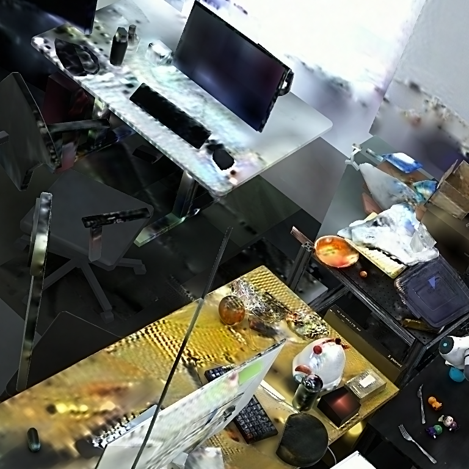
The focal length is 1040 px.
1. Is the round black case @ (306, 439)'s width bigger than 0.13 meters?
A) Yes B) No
A
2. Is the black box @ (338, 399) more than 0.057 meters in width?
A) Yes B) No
A
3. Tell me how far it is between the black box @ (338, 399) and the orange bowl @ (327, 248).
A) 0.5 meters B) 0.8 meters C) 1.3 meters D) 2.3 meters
B
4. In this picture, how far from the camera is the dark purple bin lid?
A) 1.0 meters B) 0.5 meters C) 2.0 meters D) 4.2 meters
D
